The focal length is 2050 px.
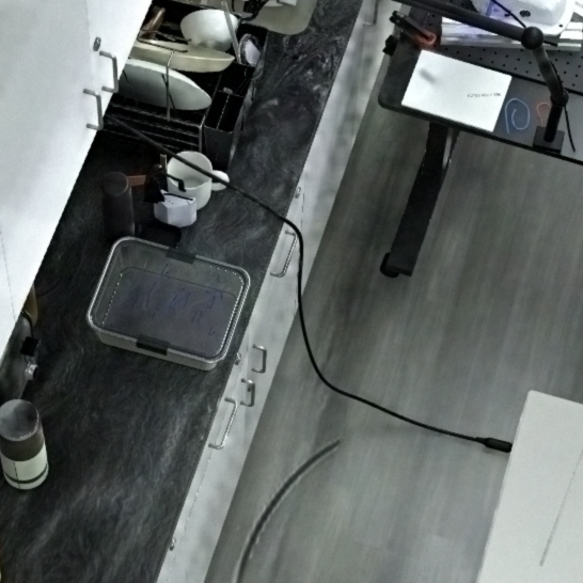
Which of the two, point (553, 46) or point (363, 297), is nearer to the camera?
point (553, 46)

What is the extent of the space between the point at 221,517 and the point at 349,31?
1076 millimetres

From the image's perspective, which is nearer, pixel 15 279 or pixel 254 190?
pixel 15 279

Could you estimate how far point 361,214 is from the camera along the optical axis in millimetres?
5030

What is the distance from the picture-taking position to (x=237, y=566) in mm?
4569

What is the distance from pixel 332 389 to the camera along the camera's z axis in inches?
180.75

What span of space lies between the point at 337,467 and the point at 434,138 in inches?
31.71

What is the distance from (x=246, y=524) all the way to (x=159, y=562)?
98.1cm

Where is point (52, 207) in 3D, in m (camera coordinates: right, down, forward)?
(-0.394, -0.138, 3.387)

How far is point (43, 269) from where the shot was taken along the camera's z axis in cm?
392.9

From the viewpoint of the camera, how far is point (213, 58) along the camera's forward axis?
4008mm

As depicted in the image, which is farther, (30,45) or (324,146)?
(324,146)

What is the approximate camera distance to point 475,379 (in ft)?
15.81

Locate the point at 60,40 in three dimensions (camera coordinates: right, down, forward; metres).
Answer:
(-0.354, -0.385, 3.135)

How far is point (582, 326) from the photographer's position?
489.9cm

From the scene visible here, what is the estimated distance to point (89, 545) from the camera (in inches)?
144.00

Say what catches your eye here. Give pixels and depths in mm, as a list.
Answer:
- clear plastic box (193,320): 3798 mm
- black tumbler (124,224): 3899 mm

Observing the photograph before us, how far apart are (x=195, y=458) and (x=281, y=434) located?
0.99 meters
